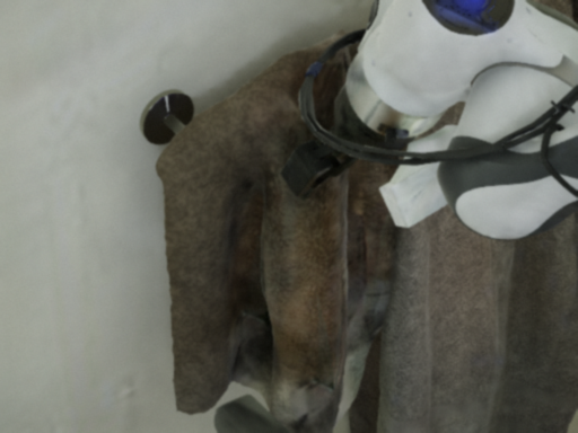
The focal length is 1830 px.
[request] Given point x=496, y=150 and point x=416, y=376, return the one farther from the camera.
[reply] Point x=416, y=376 is further.
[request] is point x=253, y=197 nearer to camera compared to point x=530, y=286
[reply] yes
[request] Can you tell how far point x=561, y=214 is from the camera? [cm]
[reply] 136 centimeters from the camera.
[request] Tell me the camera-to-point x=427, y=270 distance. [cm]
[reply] Roughly 184 centimeters from the viewpoint.
